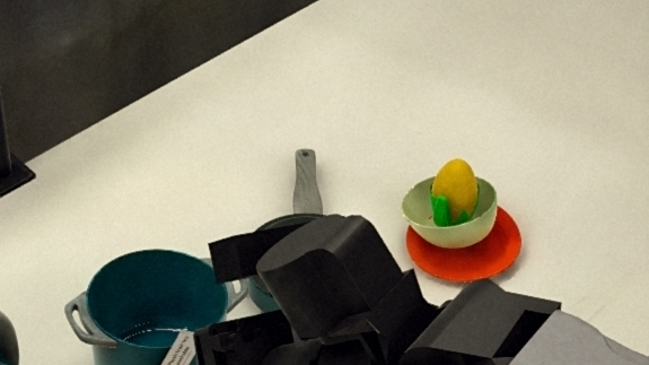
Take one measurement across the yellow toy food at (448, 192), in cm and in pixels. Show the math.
True size ≈ 4.3 cm
Edges: (430, 192), (479, 192)
Size in the image = 479 - 430 = 49 px
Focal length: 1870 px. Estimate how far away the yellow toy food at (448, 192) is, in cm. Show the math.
Distance = focal length * true size / size in the image = 1870 * 4.3 / 49 = 164.1 cm
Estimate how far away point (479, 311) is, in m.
1.014
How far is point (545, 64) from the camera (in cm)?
183.8
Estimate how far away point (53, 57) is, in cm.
247.9
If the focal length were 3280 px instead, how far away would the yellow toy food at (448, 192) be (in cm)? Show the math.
Distance = focal length * true size / size in the image = 3280 * 4.3 / 49 = 287.8 cm
